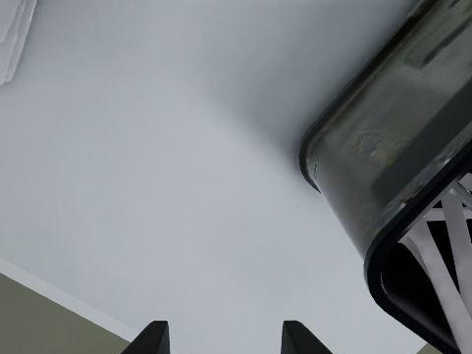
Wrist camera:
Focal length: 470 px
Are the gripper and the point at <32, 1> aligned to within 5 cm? No.
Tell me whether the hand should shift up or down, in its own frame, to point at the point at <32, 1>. For pointing at the point at <32, 1>, the required vertical shift in the gripper frame is up.
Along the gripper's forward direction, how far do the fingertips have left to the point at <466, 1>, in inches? It's 6.7 in.
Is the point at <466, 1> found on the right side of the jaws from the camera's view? Yes.
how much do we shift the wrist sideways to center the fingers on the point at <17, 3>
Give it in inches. 4.1 in left to line up with the point at <17, 3>.
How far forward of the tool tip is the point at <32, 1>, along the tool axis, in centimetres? Around 19.8 cm to go.
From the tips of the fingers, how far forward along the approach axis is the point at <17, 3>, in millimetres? It's 192 mm.
